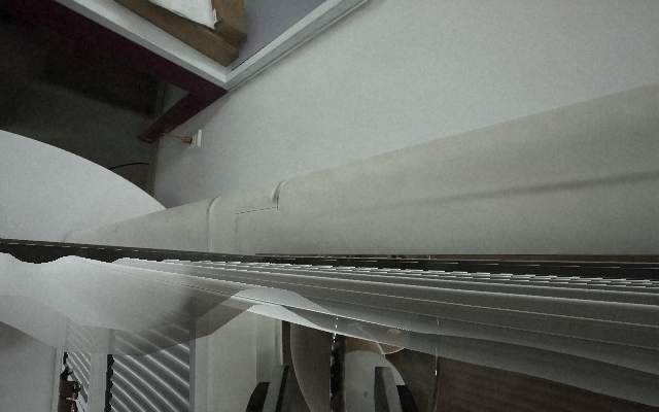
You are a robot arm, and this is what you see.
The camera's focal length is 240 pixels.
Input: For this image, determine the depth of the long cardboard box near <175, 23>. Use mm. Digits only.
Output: 619
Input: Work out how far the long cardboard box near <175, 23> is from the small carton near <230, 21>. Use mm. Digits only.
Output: 134
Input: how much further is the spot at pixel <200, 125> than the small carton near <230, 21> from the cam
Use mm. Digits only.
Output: 289
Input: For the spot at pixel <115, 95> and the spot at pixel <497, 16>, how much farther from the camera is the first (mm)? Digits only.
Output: 774
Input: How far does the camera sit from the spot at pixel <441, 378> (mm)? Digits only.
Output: 327
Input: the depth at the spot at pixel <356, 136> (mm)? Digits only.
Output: 500
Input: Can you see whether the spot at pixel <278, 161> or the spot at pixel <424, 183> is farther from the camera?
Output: spot at pixel <278, 161>
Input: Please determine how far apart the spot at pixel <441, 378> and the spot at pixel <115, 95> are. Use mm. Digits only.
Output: 1612
